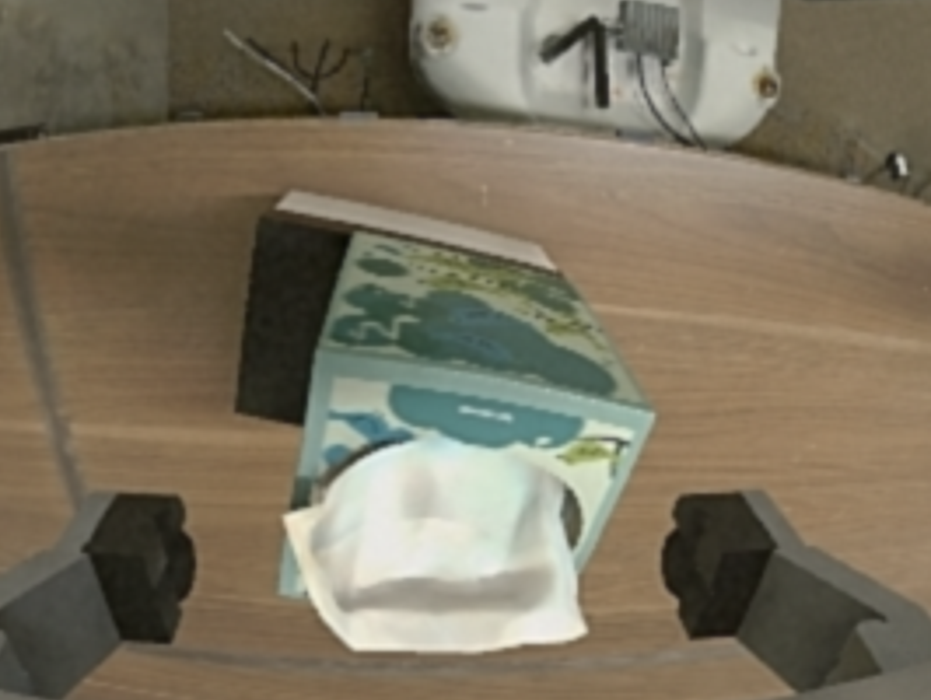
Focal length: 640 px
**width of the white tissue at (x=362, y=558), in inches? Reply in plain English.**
Edge to edge, the white tissue at (x=362, y=558) spans 3.4 inches.

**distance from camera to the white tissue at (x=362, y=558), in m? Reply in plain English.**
In camera coordinates, the white tissue at (x=362, y=558) has a depth of 0.190 metres.

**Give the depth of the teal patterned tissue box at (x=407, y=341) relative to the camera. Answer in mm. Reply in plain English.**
Looking through the camera, the teal patterned tissue box at (x=407, y=341) is about 203 millimetres away.

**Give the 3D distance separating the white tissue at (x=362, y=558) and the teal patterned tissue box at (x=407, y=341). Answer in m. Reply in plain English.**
The estimated distance from the teal patterned tissue box at (x=407, y=341) to the white tissue at (x=362, y=558) is 0.069 metres.

